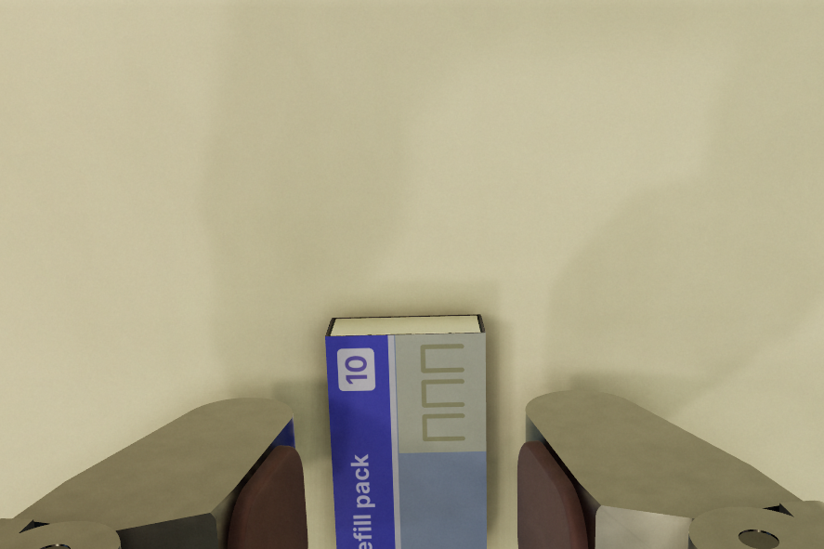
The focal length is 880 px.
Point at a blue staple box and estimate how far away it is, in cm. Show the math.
Position in the image: (433, 481)
Edges: (331, 449), (485, 446)
Apparent span = sqrt((485 - 331)**2 + (449 - 446)**2) = 154 px
Actual span ~ 3.1 cm
Depth = focal length * actual span / apparent span = 880 * 3.1 / 154 = 17.7 cm
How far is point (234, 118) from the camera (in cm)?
17.8
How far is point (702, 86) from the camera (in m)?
0.176
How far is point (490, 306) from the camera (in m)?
0.188
